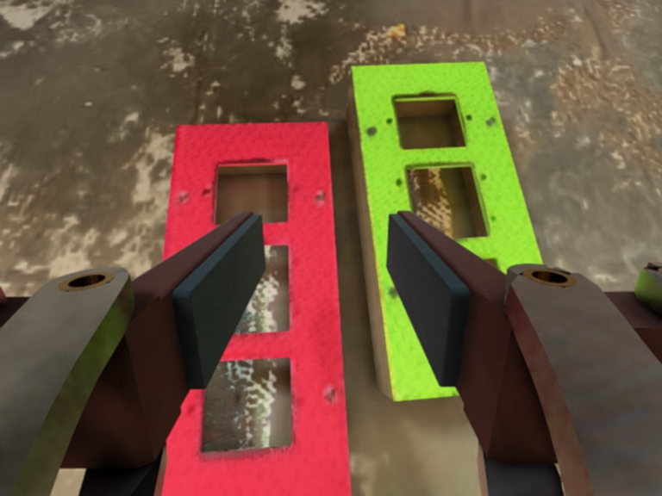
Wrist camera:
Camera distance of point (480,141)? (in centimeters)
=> 17.9 centimeters
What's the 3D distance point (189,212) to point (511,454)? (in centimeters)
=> 15.6 centimeters
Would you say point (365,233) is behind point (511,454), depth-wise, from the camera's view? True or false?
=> True
